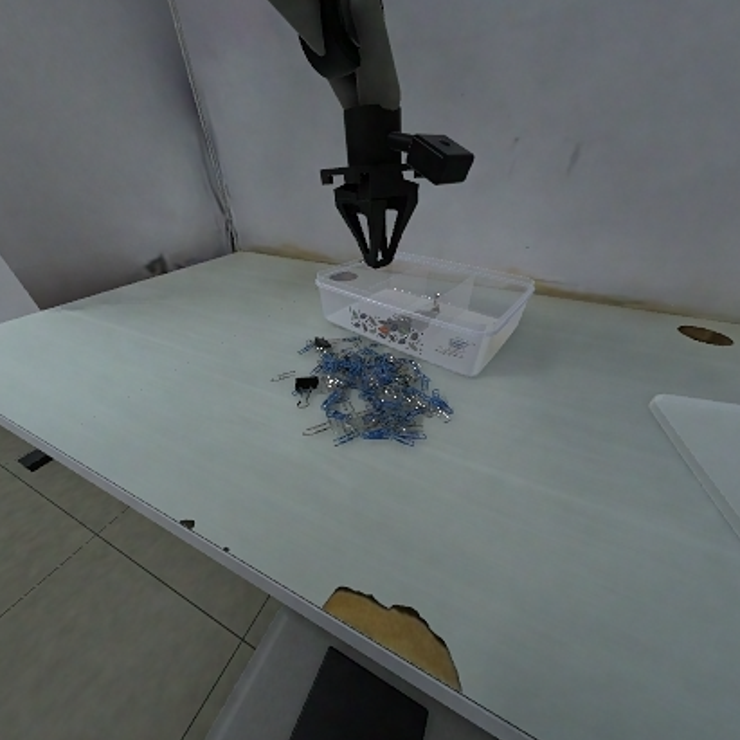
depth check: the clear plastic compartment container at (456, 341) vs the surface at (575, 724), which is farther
clear plastic compartment container at (456, 341)

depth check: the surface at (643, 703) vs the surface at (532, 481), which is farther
surface at (532, 481)

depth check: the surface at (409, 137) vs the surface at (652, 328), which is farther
surface at (652, 328)

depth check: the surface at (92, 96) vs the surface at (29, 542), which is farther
surface at (29, 542)

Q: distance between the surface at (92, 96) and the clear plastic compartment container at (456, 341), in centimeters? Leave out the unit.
74.7

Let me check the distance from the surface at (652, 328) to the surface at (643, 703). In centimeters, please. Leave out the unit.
50.6

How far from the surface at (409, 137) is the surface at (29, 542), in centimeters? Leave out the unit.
146.4

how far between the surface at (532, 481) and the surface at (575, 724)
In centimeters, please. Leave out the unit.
13.2

